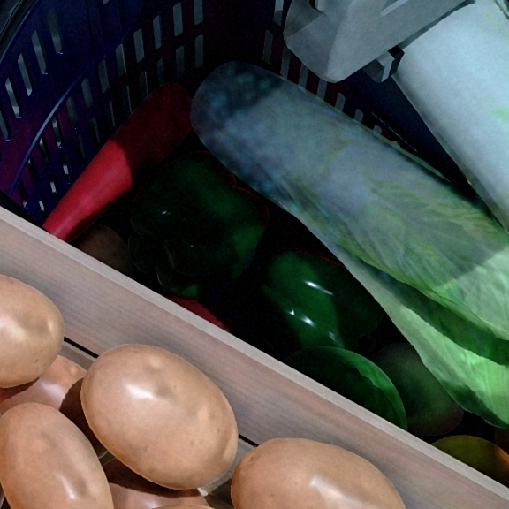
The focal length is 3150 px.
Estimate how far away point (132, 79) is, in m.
1.981
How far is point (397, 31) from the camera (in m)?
1.520
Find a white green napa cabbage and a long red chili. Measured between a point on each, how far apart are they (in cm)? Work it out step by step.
White green napa cabbage: pixel (380, 201), depth: about 191.5 cm
Long red chili: pixel (110, 175), depth: about 197.0 cm
Offset across the image: about 16.4 cm
Depth offset = 197.0 - 191.5 = 5.5 cm
Straight-line distance = sqrt(offset across the image^2 + depth offset^2) = sqrt(16.4^2 + 5.5^2) = 17.3 cm
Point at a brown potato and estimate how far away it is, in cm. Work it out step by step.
Location: (133, 396)
Edges: (92, 363), (228, 469)
Span in pixels = sqrt((228 - 92)^2 + (469 - 363)^2) = 172 px
Real span: about 8.7 cm
Distance from the camera = focal length * real span / span in pixels = 3150 * 8.7 / 172 = 159.3 cm
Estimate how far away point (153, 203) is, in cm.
196.0
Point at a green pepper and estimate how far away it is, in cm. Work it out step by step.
Location: (218, 237)
Edges: (144, 182), (241, 273)
Span in pixels = sqrt((241 - 144)^2 + (273 - 182)^2) = 133 px
Real span: about 8.7 cm
Distance from the camera = focal length * real span / span in pixels = 3150 * 8.7 / 133 = 206.1 cm
